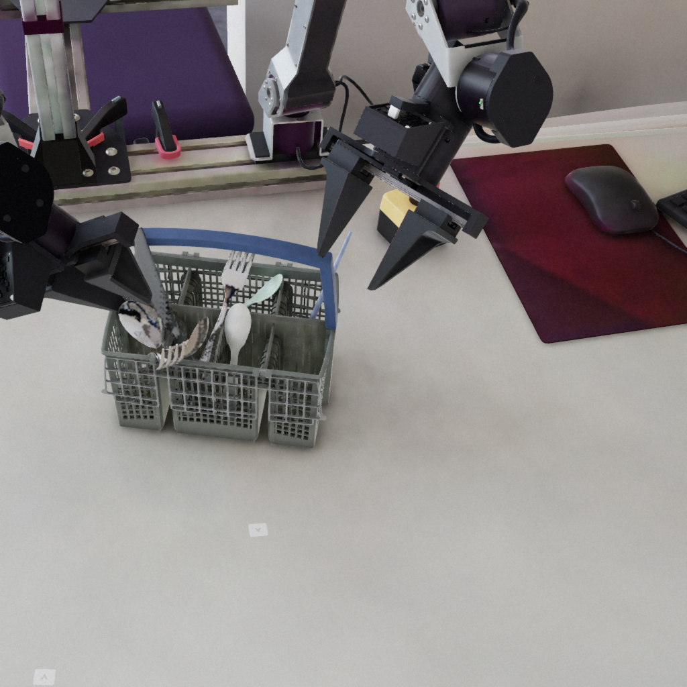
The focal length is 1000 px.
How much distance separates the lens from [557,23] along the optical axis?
8.146 feet

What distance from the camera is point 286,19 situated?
230.9 centimetres

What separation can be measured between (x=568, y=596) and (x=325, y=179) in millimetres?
639

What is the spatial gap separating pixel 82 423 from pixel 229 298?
0.686 ft

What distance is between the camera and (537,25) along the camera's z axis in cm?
247.5

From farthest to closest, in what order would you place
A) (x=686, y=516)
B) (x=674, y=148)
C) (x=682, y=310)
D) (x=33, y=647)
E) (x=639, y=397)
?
(x=674, y=148)
(x=682, y=310)
(x=639, y=397)
(x=686, y=516)
(x=33, y=647)

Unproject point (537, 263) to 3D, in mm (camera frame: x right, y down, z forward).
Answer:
(244, -100, 1263)

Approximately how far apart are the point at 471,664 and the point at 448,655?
2.2cm

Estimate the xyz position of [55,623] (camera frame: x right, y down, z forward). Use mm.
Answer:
(-259, 251, 900)

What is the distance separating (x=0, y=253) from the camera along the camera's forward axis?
2.600 feet

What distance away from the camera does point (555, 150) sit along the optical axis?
142.7 cm

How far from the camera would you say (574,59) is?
101.44 inches

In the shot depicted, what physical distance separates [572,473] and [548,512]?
0.193 feet

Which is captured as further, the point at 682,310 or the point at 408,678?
the point at 682,310

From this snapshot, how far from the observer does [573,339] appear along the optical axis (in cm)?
117.9

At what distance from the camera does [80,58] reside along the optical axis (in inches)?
56.67

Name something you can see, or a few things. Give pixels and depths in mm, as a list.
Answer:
- gray cutlery basket (270,353): 1007 mm
- silver spoon (152,331): 919 mm
- mouse (626,202): 1300 mm
- white plastic spoon (233,333): 1007 mm
- silver fork (229,276): 1013 mm

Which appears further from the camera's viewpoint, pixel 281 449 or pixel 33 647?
pixel 281 449
